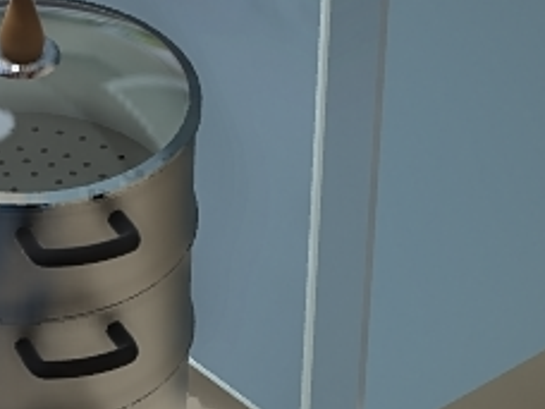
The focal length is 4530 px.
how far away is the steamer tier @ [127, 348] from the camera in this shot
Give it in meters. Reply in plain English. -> The steamer tier @ [127, 348] sits about 3.21 m away.
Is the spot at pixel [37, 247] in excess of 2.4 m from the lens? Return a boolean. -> true
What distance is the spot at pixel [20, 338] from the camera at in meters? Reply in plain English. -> I'd estimate 3.23 m.
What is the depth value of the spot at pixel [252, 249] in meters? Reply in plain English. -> That's 3.44 m.
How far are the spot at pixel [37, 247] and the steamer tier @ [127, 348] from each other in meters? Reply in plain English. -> I'd say 0.12 m.
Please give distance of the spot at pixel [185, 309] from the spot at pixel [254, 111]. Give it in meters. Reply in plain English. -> Looks like 0.16 m.
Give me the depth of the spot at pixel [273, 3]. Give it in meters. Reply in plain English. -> About 3.30 m from the camera.
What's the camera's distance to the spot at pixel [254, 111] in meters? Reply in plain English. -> It's roughly 3.37 m from the lens.
